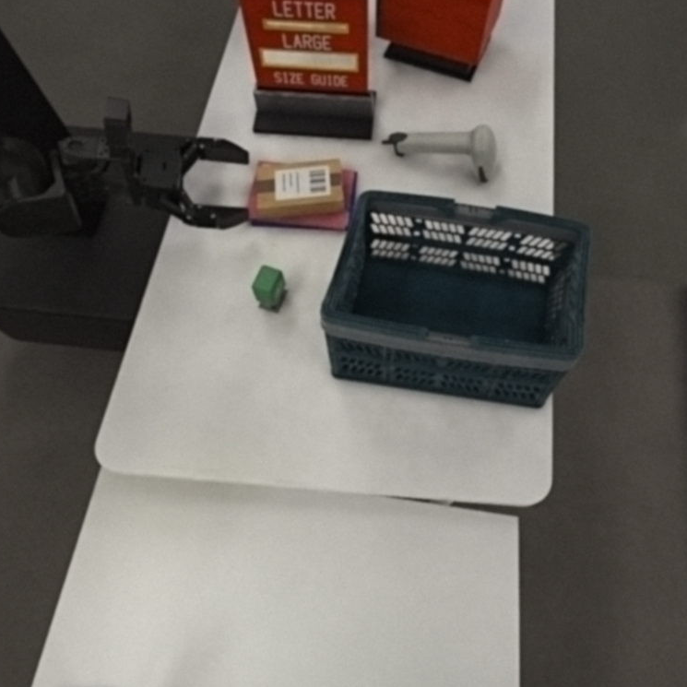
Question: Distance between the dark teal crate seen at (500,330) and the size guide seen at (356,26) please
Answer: 0.507 m

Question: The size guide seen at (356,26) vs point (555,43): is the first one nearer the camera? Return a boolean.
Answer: True

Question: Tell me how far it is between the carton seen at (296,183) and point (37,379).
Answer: 1.186 m

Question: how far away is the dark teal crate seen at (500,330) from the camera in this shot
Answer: 0.803 m

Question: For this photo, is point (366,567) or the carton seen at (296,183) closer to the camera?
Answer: Point (366,567)

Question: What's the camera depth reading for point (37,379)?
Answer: 1.652 m

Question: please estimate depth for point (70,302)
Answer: 1.341 m

